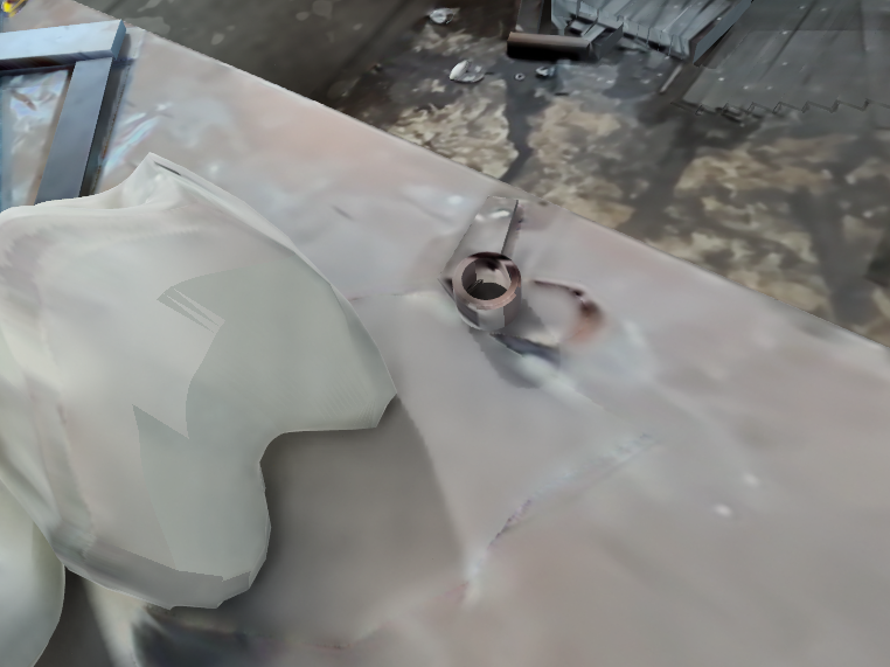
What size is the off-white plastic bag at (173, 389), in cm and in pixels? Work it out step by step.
Actual size: about 18.1 cm
Opposite edges: (53, 200), (268, 538)
Size in the image = sqrt((268 - 53)^2 + (538 - 200)^2) = 401 px
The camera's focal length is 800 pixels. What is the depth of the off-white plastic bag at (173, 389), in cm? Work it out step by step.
Distance = focal length * actual size / size in the image = 800 * 18.1 / 401 = 36.1 cm
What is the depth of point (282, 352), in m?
0.36
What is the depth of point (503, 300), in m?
0.41
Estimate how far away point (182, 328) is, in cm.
34.5
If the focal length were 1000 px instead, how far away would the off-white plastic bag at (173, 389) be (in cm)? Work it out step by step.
Distance = focal length * actual size / size in the image = 1000 * 18.1 / 401 = 45.1 cm
